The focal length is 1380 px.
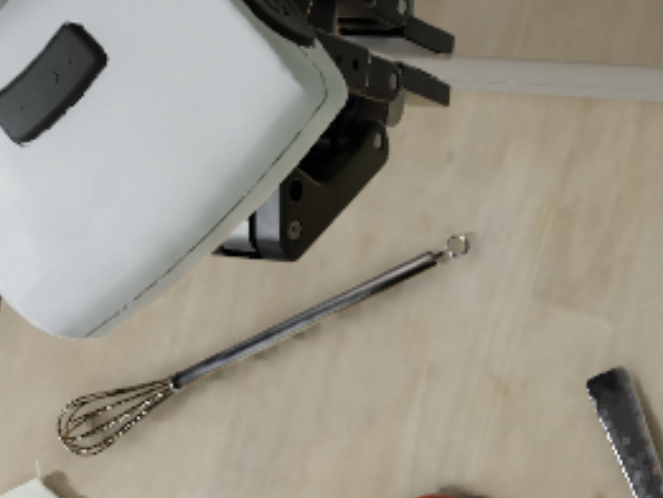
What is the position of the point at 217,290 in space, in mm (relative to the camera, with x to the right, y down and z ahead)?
(-44, 16, 561)

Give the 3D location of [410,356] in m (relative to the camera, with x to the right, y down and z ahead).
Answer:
(0.030, 0.041, 0.534)

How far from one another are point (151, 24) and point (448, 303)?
0.32 metres

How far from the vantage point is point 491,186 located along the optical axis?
53.1 cm

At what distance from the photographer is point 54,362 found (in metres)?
0.58

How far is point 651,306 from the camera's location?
0.51 metres

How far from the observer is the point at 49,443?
57.6 cm

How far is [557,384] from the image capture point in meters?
0.52

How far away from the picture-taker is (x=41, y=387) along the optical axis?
1.901 feet

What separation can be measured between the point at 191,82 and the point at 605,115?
1.068 ft

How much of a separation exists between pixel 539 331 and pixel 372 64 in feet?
0.58

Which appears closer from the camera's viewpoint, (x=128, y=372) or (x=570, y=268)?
(x=570, y=268)

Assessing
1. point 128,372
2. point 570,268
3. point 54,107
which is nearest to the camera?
point 54,107

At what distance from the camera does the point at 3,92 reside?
0.23 m

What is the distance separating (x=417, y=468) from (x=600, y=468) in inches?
2.73

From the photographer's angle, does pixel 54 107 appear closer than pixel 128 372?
Yes

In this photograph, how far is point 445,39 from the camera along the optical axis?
0.42 metres
